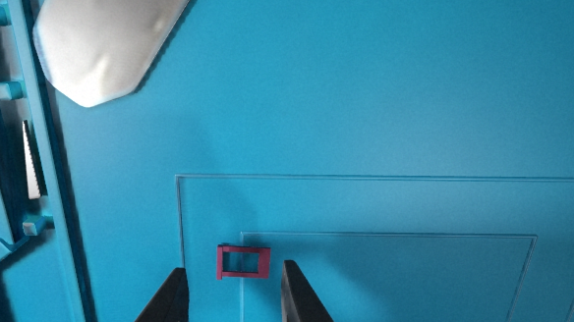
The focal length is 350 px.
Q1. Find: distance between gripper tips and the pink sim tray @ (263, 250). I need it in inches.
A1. roughly 0.8 inches

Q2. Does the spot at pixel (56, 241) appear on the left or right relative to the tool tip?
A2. left

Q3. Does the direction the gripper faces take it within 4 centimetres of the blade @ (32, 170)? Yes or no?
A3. no

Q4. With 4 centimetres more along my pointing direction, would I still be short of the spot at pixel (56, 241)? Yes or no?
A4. no

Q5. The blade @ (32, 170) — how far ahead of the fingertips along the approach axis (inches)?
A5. roughly 0.9 inches

